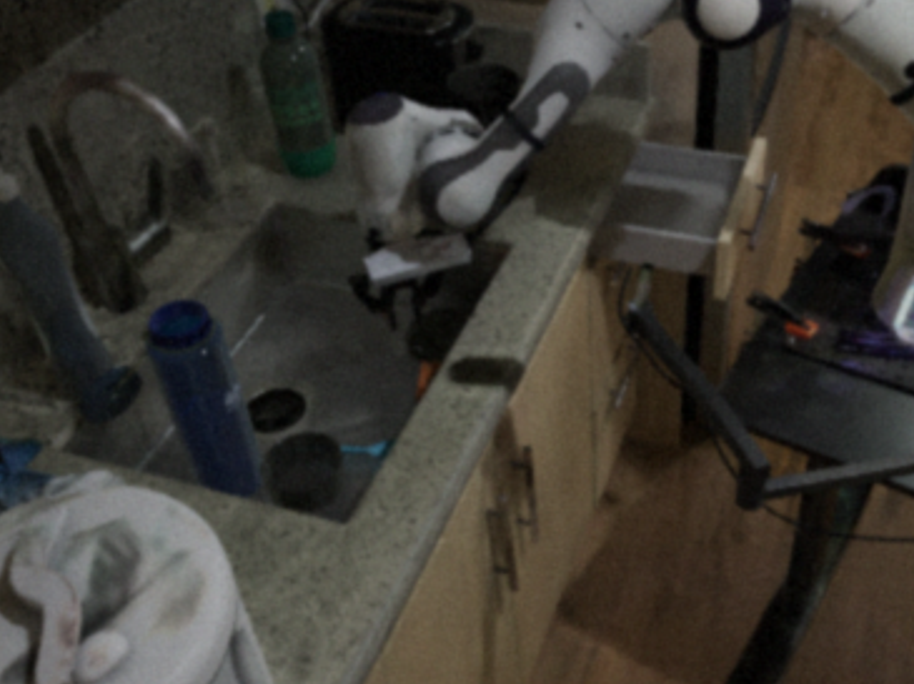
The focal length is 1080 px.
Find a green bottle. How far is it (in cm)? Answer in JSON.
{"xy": [301, 81], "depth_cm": 157.9}
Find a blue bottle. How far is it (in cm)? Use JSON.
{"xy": [196, 417], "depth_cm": 129.0}
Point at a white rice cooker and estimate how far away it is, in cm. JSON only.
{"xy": [51, 642], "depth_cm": 75.7}
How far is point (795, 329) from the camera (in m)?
1.528
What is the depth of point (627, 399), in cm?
222.4
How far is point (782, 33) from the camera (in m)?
1.793
